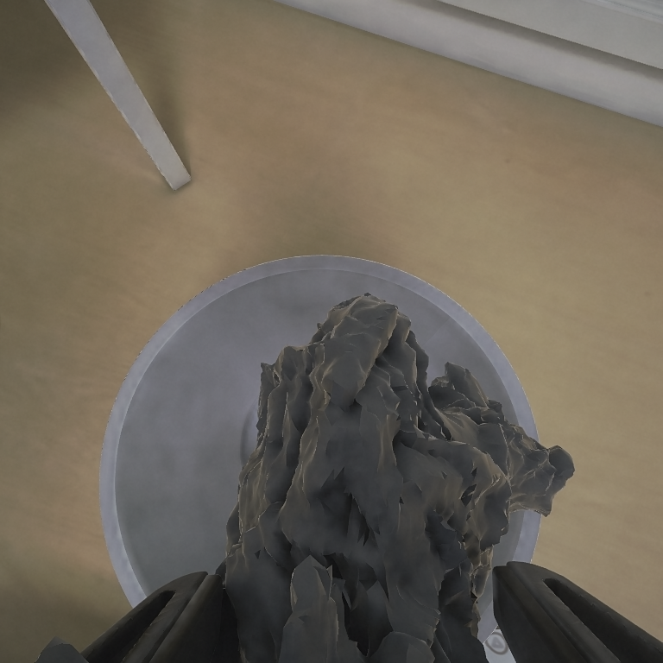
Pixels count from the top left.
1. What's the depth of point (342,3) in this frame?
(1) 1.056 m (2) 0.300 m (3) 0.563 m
(3) 0.563 m
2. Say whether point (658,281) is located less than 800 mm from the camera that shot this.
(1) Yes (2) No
(1) Yes
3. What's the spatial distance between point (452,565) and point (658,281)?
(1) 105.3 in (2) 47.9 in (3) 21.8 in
(3) 21.8 in
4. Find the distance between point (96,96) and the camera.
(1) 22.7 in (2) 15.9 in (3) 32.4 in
(1) 22.7 in
